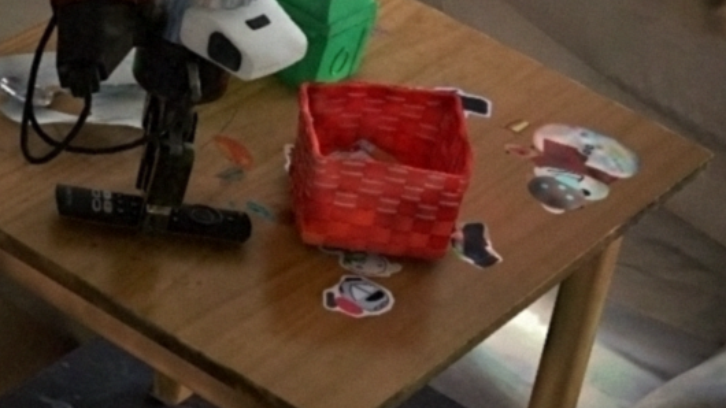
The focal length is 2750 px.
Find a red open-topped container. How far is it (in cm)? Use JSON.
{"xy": [411, 196], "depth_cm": 215.5}
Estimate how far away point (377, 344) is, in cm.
209.1
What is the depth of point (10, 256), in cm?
219.6
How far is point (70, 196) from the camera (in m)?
2.142
